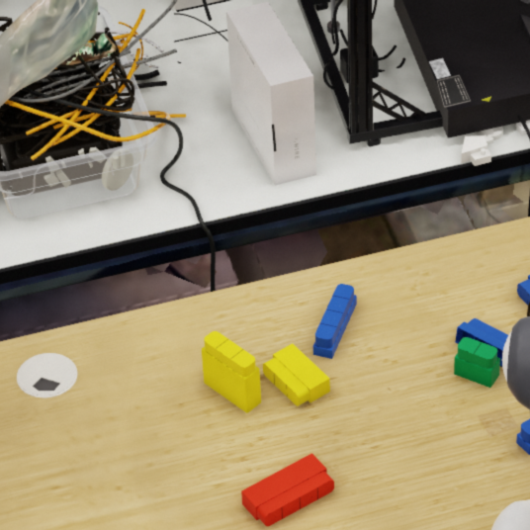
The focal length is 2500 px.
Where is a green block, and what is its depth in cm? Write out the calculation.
Pixel: (480, 367)
Edge pixels: (456, 354), (499, 370)
Apparent span = sqrt((499 - 456)^2 + (370 - 354)^2) = 46 px
Physical span ≈ 6.9 cm
Distance = focal length * physical span / apparent span = 2500 * 6.9 / 46 = 375.0 cm
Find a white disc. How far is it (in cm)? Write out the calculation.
Pixel: (64, 375)
Edge pixels: (18, 374), (75, 374)
Apparent span = 75 - 18 = 57 px
Physical span ≈ 9.0 cm
Distance = focal length * physical span / apparent span = 2500 * 9.0 / 57 = 394.7 cm
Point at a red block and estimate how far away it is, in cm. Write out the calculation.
Pixel: (300, 475)
Edge pixels: (249, 511), (327, 469)
Apparent span = sqrt((327 - 249)^2 + (511 - 469)^2) = 89 px
Physical span ≈ 13.2 cm
Distance = focal length * physical span / apparent span = 2500 * 13.2 / 89 = 370.8 cm
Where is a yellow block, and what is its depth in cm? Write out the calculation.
Pixel: (295, 367)
Edge pixels: (273, 354), (319, 398)
Apparent span = sqrt((319 - 273)^2 + (398 - 354)^2) = 64 px
Physical span ≈ 10.0 cm
Distance = focal length * physical span / apparent span = 2500 * 10.0 / 64 = 390.6 cm
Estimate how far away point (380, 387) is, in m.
3.806
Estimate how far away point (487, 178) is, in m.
4.154
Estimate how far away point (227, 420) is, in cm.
377.3
